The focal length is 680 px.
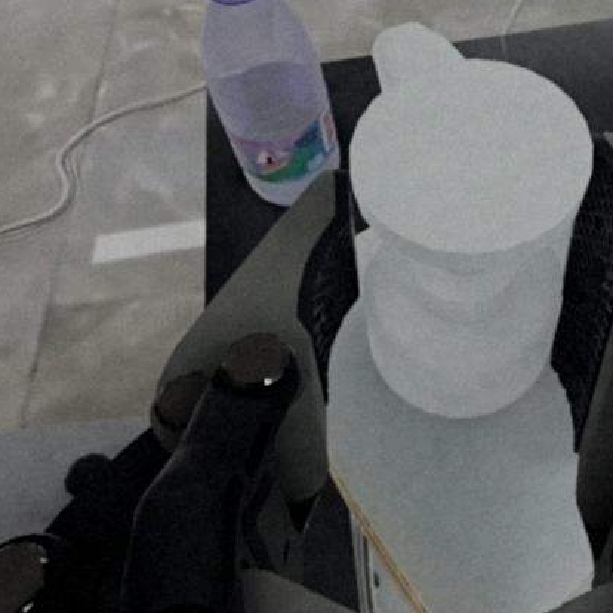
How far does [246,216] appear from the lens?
524mm

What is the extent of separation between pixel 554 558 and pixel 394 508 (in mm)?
33

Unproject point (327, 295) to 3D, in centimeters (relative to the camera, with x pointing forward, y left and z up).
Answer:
(11.7, -0.5, 0.3)

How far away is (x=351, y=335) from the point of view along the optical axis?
153mm

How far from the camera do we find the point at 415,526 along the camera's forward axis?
147mm

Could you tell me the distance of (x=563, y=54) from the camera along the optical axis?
535mm

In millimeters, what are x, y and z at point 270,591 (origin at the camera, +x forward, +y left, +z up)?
(76, 2, -26)

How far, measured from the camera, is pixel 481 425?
136mm

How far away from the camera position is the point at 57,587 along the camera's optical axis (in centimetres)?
8.8

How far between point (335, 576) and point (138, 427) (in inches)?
22.67

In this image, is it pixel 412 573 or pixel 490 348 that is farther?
pixel 412 573

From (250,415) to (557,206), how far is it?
1.74 inches

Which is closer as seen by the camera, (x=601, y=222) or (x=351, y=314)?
(x=601, y=222)

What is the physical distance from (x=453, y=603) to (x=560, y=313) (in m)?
0.06

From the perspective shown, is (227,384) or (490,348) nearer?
(227,384)

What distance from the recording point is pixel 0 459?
94.8cm

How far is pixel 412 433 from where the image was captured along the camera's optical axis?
142 mm

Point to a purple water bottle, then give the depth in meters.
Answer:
[249, 51], 0.382 meters
